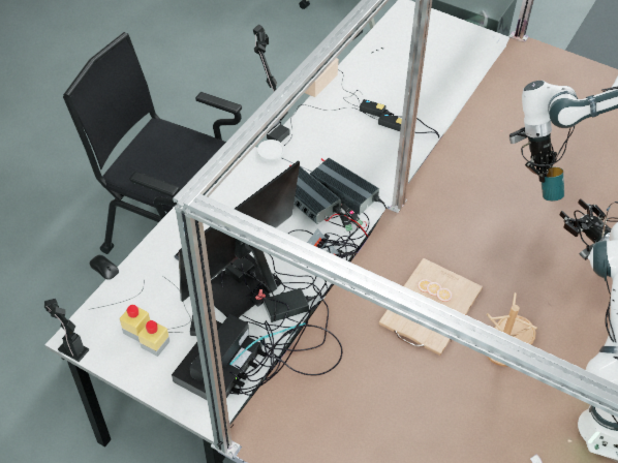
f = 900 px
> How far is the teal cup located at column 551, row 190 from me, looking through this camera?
approximately 10.3 ft
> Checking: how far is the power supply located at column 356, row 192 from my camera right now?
approximately 11.1 ft
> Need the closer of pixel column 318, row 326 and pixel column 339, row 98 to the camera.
pixel column 318, row 326
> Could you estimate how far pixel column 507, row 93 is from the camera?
approximately 12.6 ft
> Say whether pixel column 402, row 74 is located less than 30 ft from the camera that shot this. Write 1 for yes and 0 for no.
1
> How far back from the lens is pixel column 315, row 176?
approximately 11.3 ft
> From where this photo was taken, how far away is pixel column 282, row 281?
approximately 10.5 ft
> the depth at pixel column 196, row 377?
approximately 9.4 ft
